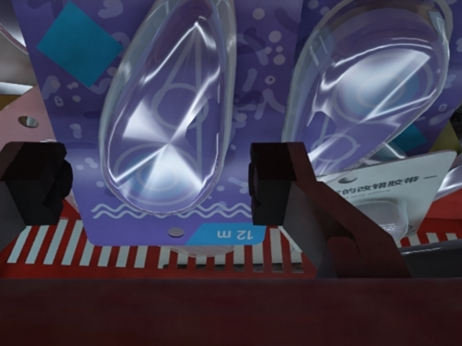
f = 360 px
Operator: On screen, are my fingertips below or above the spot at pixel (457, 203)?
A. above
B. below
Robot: A.
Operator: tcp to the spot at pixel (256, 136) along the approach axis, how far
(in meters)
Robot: 0.013 meters
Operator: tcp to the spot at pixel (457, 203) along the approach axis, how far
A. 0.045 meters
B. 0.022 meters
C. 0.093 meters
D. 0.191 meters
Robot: C.
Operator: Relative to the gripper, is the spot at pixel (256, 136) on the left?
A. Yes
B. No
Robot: B.
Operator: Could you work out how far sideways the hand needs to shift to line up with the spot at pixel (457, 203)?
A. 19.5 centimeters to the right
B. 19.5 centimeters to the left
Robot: A.
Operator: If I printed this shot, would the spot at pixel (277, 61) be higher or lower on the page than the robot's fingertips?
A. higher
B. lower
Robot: A.
